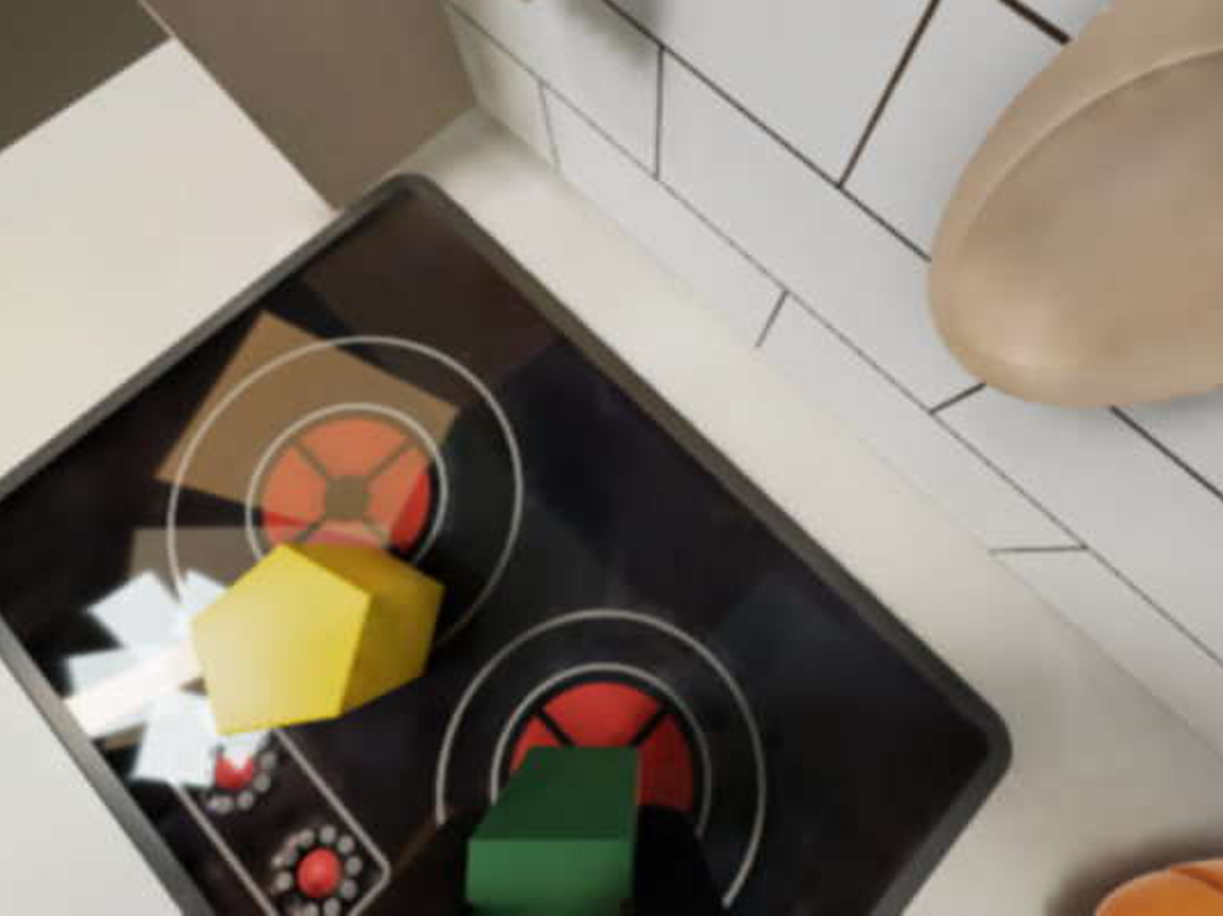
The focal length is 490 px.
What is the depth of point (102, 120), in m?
0.184
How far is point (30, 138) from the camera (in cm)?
18.2
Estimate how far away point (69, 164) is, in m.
0.180
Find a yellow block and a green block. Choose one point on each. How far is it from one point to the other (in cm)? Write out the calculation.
Yellow block: at (345, 602), depth ≈ 10.8 cm
Green block: at (579, 800), depth ≈ 9.0 cm
Difference in the image plane ≈ 6.2 cm
Depth difference = 10.8 − 9.0 = 1.8 cm
Distance = √(difference in the image plane² + depth difference²) = √(6.2² + 1.8²) = 6.5 cm
